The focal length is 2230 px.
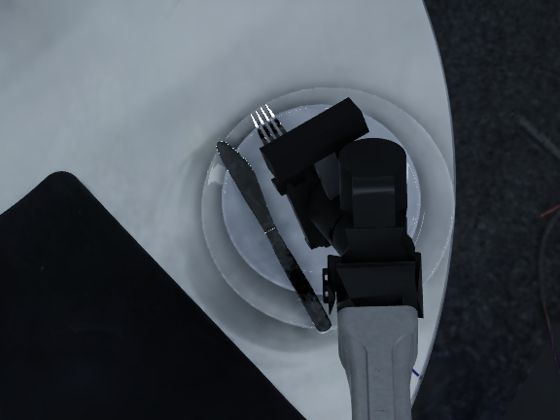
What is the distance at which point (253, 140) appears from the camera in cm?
214.2

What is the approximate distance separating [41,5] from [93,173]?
0.187m

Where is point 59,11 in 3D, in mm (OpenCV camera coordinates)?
(-220, -198, 2226)

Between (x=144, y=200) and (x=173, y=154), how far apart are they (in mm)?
55

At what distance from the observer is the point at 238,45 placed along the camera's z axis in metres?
2.208

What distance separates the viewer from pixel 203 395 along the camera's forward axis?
2.097 meters

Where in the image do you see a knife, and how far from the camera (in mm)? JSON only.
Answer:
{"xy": [262, 211], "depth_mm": 2116}

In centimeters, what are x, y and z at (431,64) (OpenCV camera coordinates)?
(14.9, -14.3, 219.4)

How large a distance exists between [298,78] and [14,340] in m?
0.379

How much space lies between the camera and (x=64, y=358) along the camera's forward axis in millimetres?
2114

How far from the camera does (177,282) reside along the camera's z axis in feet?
7.004

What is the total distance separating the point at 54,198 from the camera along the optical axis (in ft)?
7.097

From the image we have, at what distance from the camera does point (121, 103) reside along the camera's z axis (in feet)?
7.197

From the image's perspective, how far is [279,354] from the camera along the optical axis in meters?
2.109

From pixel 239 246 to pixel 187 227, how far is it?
0.070 metres
